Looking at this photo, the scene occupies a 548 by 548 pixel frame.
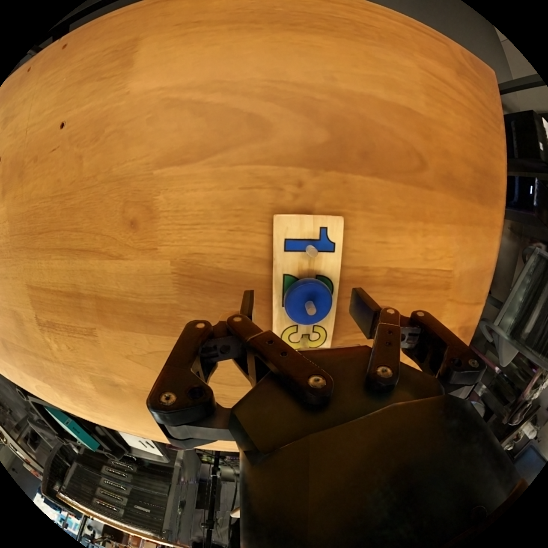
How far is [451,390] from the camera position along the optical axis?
6.8 cm

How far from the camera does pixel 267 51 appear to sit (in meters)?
0.125

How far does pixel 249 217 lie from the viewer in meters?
0.172

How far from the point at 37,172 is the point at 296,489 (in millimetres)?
322

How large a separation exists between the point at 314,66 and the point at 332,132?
65mm

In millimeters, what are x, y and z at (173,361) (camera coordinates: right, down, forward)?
(-40, 35, 81)

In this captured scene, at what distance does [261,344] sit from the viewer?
0.291 ft

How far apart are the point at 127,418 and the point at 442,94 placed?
57.5 cm

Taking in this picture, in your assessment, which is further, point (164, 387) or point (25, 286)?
point (25, 286)

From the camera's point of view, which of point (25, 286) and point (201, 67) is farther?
point (25, 286)

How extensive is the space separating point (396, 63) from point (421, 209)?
5.90 inches

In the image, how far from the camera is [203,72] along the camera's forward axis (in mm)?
129

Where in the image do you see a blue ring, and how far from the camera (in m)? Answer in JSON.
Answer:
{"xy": [294, 303], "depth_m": 0.172}

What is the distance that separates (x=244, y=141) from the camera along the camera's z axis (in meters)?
0.153

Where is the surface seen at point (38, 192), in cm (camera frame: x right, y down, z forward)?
(-25.8, -9.0, 14.2)

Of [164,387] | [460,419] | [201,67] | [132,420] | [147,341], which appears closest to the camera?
[460,419]

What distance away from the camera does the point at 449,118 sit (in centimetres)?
14.5

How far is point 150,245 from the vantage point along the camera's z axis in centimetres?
17.3
